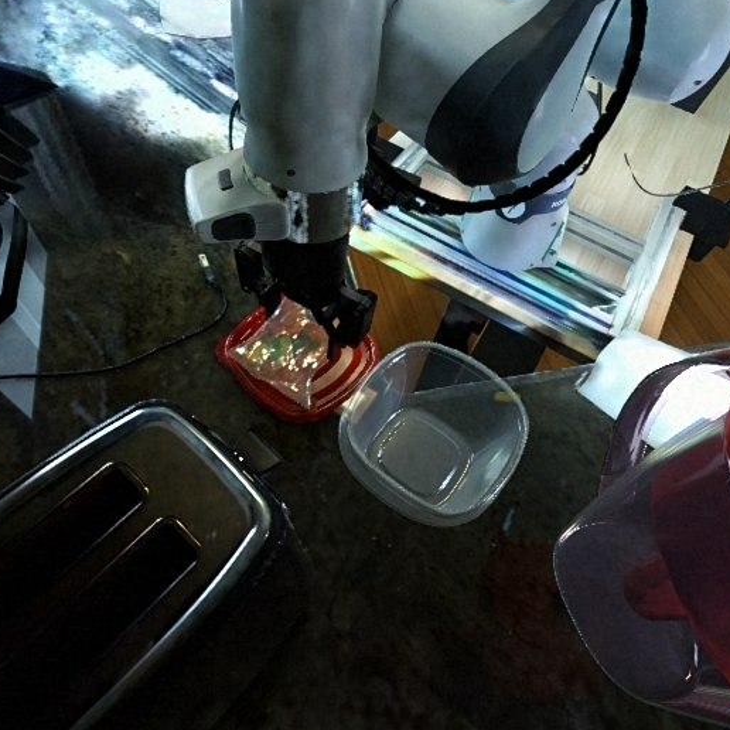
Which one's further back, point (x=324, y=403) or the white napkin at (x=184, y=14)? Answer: Given point (x=324, y=403) and the white napkin at (x=184, y=14), the farther one from the lens is the white napkin at (x=184, y=14).
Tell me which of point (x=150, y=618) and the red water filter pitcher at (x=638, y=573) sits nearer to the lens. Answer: Of the two, point (x=150, y=618) and the red water filter pitcher at (x=638, y=573), the one nearest the camera is point (x=150, y=618).
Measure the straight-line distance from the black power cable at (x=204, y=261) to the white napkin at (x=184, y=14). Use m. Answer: The real-world distance between the black power cable at (x=204, y=261) and the white napkin at (x=184, y=14) is approximately 0.661m.
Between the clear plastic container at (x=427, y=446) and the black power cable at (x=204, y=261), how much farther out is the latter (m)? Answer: The front-to-back separation from the clear plastic container at (x=427, y=446) back to the black power cable at (x=204, y=261) is 0.085m.
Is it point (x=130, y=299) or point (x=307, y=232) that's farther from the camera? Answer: From the camera's viewpoint, the farther of point (x=130, y=299) and point (x=307, y=232) is point (x=130, y=299).
